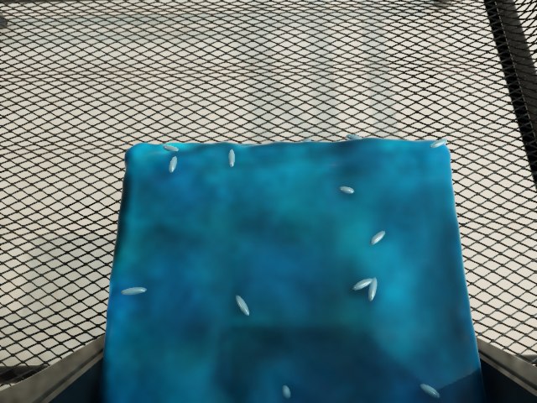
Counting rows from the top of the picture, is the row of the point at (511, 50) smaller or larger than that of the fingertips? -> smaller
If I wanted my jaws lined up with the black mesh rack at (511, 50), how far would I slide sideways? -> right 9.6 cm
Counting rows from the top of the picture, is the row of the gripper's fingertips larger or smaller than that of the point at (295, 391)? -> smaller
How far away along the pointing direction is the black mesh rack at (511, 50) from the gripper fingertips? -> 13.8 cm
